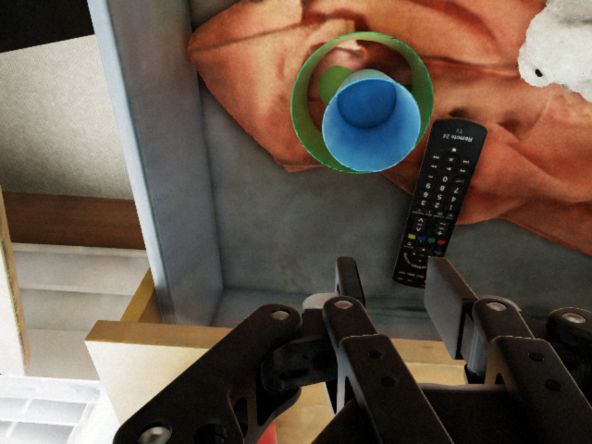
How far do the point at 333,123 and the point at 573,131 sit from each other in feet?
0.708

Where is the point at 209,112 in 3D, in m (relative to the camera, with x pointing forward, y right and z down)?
(0.440, -0.092, -0.116)

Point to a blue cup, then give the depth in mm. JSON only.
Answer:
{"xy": [384, 134], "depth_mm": 384}

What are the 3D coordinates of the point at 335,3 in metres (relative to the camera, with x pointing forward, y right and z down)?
(0.356, 0.034, -0.188)

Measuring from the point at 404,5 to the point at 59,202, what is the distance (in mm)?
1117

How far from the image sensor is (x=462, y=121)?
0.384m

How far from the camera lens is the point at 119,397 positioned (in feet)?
1.126

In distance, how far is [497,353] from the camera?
9.6 cm

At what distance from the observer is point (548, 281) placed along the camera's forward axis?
51.3 cm

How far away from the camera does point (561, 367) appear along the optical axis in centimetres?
8.6

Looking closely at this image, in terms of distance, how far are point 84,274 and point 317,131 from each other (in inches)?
39.17

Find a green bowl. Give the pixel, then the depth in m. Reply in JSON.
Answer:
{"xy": [426, 95], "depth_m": 0.359}

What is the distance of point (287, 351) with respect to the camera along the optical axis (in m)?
0.113

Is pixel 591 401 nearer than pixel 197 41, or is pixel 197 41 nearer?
pixel 591 401

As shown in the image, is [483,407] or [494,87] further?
[494,87]

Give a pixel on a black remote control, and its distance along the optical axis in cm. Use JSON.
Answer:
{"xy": [460, 139], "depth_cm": 39.1}

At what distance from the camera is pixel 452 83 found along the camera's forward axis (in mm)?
382

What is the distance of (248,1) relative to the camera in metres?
0.369

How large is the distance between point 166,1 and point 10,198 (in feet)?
3.584

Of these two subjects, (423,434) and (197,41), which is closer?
(423,434)
